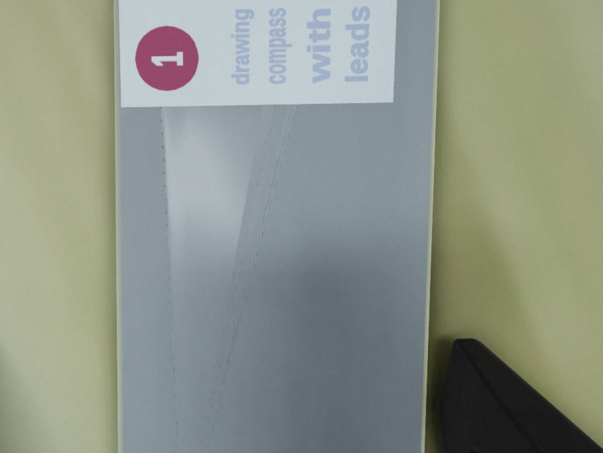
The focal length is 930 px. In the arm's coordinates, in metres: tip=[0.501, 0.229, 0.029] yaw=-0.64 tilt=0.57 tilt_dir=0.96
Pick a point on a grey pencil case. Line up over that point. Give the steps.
Grey pencil case: at (306, 287)
Where the gripper would land: (191, 364)
Error right in the picture ≈ 0.015 m
Error up in the picture ≈ 0.011 m
Picture right, in the arm's axes = (cos(yaw), sin(yaw)) = (cos(-0.64), sin(-0.64)) = (0.802, -0.597)
Picture up, in the arm's axes = (-sin(yaw), cos(yaw)) = (0.597, 0.802)
Move = error right × picture right + error up × picture up = 0.015 × (0.802, -0.597) + 0.011 × (0.597, 0.802) = (0.019, 0.000) m
Target = tip + move = (0.501, 0.229) + (0.019, 0.000) = (0.520, 0.229) m
Length of the move = √(0.019² + 0.000²) = 0.019 m
Already lined up (within 0.02 m)? 0.019 < 0.02, so yes
